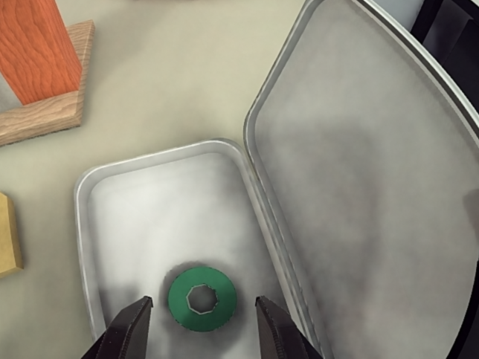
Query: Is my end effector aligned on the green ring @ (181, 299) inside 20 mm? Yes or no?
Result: yes
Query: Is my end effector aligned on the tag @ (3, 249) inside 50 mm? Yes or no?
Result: no
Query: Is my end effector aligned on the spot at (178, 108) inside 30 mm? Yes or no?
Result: no
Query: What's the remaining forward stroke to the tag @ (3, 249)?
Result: 2.2 cm
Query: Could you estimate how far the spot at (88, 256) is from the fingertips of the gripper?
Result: 5.8 cm
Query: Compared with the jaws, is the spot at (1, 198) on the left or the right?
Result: left
